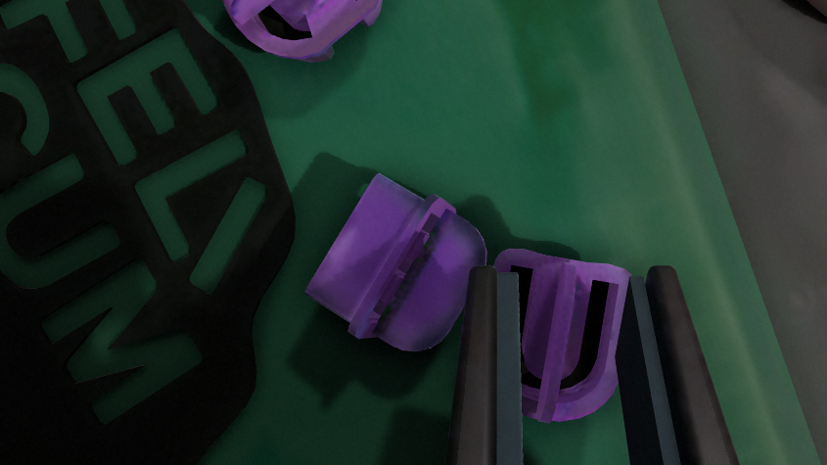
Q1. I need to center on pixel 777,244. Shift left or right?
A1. That's right.

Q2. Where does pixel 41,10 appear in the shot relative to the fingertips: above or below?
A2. In the shot, pixel 41,10 is above the fingertips.

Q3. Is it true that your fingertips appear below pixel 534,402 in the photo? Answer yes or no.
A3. No.

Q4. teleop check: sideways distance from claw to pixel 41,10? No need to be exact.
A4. 10 cm left, more or less.

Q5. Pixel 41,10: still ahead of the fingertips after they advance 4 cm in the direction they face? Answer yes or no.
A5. Yes.

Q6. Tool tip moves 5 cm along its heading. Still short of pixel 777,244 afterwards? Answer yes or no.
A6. No.

